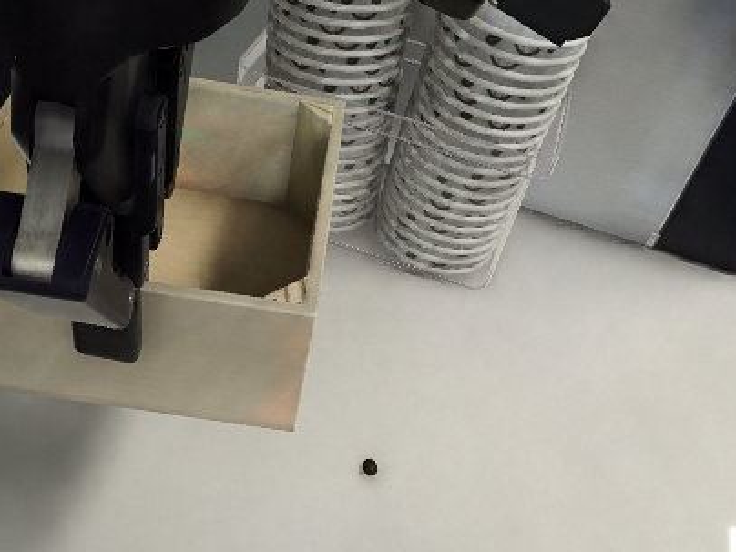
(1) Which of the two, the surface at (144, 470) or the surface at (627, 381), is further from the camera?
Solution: surface at (627, 381)
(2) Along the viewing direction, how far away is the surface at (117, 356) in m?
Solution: 0.273
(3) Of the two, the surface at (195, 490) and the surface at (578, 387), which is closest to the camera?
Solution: surface at (195, 490)
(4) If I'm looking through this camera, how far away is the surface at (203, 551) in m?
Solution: 0.403
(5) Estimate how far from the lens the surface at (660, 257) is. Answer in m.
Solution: 0.648
